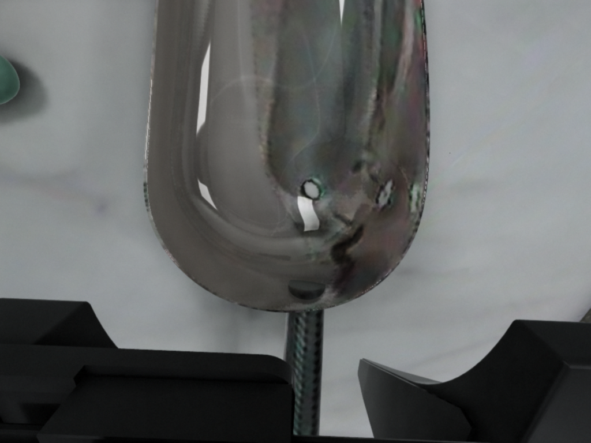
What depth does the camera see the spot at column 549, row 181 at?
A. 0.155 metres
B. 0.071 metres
A. 0.155 metres
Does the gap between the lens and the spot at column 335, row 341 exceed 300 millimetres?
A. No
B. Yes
A. No
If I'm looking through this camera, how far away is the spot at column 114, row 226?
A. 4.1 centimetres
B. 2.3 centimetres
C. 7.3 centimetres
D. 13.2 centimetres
D. 13.2 centimetres
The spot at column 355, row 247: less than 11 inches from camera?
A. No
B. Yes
B. Yes
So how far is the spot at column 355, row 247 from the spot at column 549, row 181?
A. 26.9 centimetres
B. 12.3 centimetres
B. 12.3 centimetres
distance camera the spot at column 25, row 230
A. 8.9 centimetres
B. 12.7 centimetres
B. 12.7 centimetres
